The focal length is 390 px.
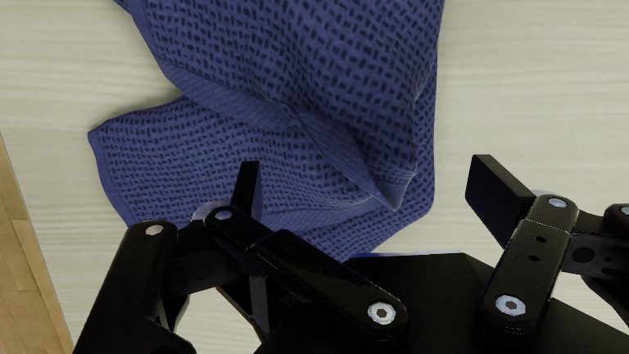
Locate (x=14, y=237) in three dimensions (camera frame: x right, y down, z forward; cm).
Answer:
(-83.5, 16.7, 108.7)

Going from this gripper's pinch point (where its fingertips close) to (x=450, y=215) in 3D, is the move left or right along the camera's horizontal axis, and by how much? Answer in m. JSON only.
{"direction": "right", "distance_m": 0.068}

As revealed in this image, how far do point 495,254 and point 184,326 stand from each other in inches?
9.00

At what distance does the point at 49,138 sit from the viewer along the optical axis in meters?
0.217

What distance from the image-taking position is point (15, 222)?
1065mm

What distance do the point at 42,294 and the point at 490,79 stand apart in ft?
4.612

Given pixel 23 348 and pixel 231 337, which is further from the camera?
pixel 23 348

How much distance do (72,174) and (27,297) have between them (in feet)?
4.153

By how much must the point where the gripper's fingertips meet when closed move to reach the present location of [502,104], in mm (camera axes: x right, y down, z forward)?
(86, -35, 47)

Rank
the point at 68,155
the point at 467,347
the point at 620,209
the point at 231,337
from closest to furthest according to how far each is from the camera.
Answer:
the point at 467,347 < the point at 620,209 < the point at 68,155 < the point at 231,337

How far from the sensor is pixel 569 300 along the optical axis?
294 millimetres

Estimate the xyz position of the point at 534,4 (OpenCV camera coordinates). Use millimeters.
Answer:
(110, -86, 196)

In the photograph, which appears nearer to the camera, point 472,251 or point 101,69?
point 101,69

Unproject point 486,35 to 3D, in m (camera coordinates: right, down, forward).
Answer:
(0.089, -0.073, 0.202)

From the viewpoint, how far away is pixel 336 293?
79 millimetres

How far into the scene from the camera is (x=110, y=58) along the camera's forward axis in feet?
0.652

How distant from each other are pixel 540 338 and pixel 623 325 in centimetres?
32.0

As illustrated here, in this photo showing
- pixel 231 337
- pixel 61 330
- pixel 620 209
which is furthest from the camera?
pixel 61 330

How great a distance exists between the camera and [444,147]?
23.1 cm

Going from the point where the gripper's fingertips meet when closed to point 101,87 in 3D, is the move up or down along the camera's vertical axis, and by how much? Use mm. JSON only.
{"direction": "up", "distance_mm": 42}

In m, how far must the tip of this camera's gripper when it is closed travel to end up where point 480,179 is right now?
0.049

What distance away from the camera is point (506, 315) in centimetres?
7.4

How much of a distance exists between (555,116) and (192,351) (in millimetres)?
232

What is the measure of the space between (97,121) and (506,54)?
0.732ft

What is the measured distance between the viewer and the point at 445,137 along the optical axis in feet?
0.747

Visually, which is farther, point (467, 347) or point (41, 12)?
point (41, 12)

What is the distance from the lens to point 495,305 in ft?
0.251
